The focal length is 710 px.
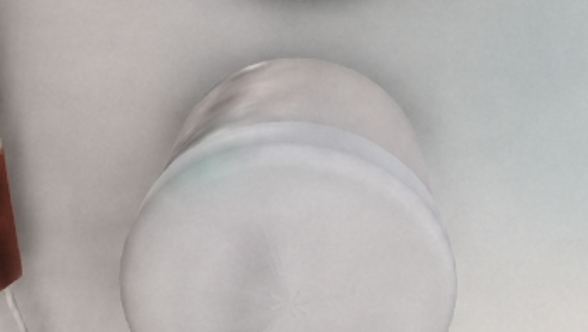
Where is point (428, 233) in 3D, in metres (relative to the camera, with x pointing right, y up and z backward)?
(0.023, -0.011, -0.117)

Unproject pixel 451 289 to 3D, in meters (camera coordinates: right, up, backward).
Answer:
(0.028, -0.022, -0.122)

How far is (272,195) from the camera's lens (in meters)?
0.116

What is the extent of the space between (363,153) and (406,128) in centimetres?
3.9

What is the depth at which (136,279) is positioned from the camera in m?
0.124

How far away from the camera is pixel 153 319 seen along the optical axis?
127 mm

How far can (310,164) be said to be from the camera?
0.113 m

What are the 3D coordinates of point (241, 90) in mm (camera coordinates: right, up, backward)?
(-10, 15, -145)

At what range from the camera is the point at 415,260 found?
0.120m

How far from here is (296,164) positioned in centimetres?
11.3

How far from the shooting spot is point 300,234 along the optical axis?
119mm

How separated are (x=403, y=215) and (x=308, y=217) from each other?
0.62 inches

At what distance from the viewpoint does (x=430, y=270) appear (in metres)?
0.120

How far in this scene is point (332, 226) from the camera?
0.118 meters
